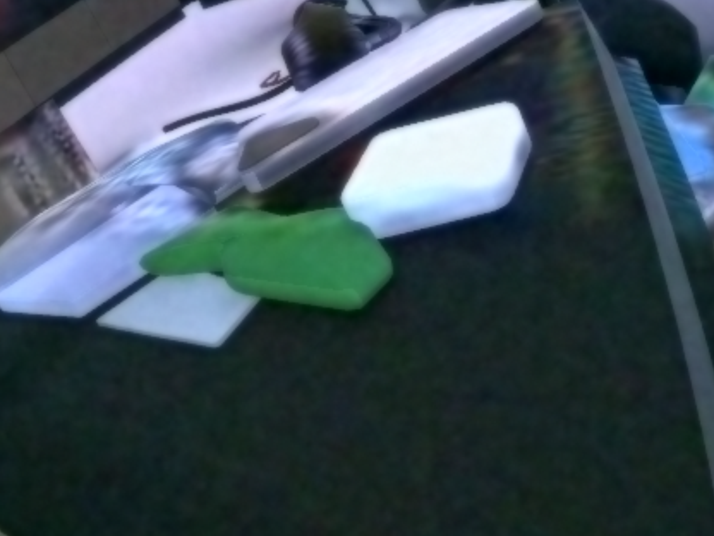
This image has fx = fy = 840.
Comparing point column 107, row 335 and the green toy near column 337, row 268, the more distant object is point column 107, row 335.
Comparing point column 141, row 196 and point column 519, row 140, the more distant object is point column 141, row 196.
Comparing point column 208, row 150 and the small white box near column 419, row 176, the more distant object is point column 208, row 150.
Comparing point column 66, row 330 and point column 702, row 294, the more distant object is point column 66, row 330.
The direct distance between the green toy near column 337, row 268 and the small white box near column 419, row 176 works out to 3.4 centimeters.
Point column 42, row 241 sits 33.1 centimeters from the camera.
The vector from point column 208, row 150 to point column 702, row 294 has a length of 20.0 centimeters.
